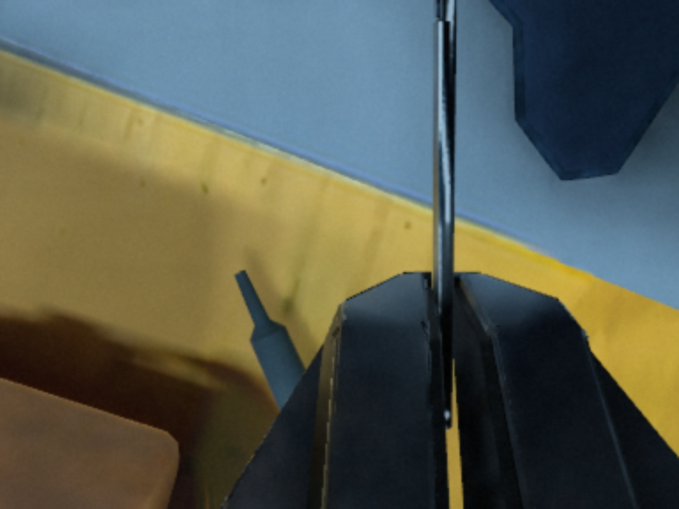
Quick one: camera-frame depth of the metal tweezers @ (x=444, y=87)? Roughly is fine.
about 10 centimetres
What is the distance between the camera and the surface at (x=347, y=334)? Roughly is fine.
about 8 centimetres
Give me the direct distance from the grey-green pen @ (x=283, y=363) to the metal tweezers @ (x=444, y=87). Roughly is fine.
about 7 centimetres
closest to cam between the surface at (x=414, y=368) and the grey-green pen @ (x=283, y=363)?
the surface at (x=414, y=368)
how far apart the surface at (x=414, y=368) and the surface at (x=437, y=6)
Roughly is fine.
about 4 centimetres
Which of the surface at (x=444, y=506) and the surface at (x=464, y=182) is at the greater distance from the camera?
the surface at (x=464, y=182)
